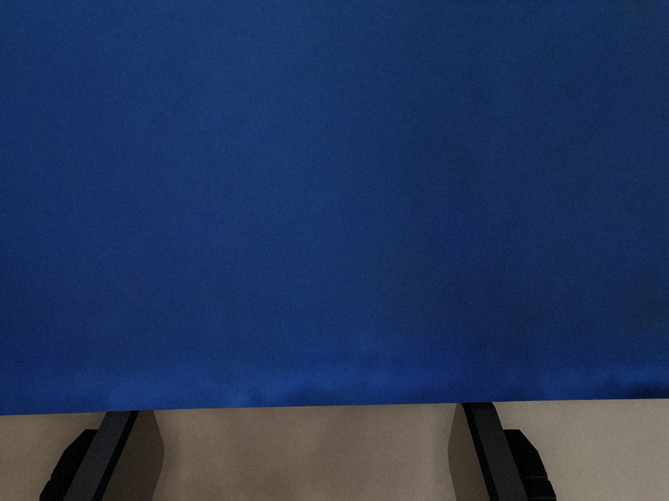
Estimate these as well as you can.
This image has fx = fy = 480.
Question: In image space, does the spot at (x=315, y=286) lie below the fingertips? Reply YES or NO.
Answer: NO.

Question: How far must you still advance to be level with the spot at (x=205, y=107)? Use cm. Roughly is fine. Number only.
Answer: 1

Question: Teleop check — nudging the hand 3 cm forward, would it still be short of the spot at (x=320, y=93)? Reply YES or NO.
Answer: NO.

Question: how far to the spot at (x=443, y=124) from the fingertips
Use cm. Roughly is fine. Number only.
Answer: 7

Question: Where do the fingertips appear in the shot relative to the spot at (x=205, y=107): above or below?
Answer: Below.

